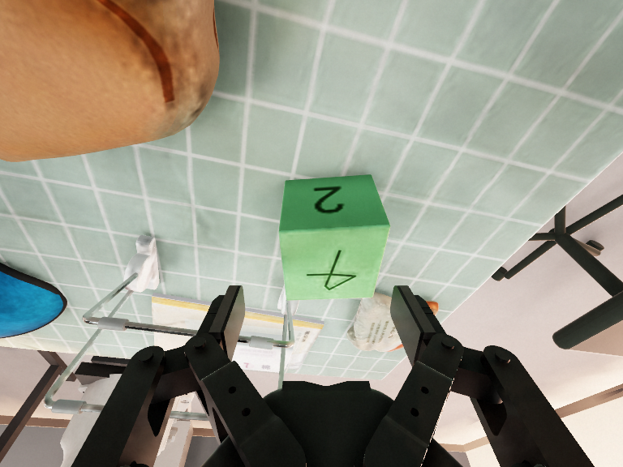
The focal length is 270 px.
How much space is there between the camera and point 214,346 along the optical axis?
10.6 centimetres

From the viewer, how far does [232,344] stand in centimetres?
12.8

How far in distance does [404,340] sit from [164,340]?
33.3 centimetres

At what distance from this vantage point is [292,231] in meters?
0.161

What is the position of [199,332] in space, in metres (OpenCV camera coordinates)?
(-0.051, 0.045, 0.120)

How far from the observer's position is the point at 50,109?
11.1 centimetres

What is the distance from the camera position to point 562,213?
1.021 metres

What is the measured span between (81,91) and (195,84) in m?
0.044

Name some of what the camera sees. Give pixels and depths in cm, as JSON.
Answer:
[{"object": "metal wire rack", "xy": [142, 278], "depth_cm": 23.6}, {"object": "green cube", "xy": [324, 262], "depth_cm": 17.9}]

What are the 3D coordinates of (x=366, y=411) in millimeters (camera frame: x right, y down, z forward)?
(17, 57, 85)

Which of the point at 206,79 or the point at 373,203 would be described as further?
the point at 373,203

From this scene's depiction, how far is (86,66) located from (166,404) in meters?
0.134

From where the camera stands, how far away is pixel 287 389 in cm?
9.3

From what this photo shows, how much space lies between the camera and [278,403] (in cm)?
8.7

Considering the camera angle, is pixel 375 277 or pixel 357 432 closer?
pixel 357 432

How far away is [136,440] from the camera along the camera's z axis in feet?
0.263

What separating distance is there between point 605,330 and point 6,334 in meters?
1.362

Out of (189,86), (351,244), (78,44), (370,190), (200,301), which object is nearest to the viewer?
(78,44)
